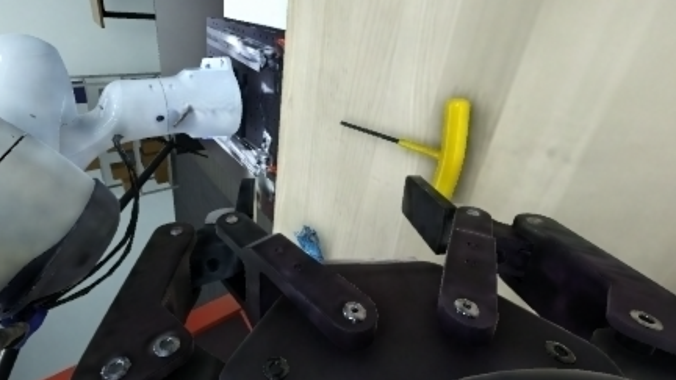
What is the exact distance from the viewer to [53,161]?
0.21 metres

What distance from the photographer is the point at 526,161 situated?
20.2 cm

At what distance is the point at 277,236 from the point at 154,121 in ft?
1.71

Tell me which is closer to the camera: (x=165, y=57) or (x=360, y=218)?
(x=360, y=218)

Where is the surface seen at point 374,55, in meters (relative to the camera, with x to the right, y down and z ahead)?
(0.026, -0.112, 0.252)

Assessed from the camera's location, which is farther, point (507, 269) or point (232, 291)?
point (507, 269)

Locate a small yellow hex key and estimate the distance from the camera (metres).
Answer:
[456,110], 0.207 metres

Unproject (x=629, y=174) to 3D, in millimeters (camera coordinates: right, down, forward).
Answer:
(132, -10, 174)

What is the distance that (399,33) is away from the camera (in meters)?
0.23

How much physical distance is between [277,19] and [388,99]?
15.42 inches

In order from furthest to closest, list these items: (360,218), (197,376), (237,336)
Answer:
(237,336), (360,218), (197,376)

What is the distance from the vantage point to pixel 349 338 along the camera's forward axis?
0.232ft

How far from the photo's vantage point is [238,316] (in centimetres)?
167.3

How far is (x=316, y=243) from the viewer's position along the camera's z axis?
0.37 metres

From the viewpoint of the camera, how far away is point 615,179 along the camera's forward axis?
7.02 inches

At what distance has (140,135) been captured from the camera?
0.49 meters

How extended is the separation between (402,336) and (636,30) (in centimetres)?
17.3

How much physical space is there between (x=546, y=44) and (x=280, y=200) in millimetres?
324
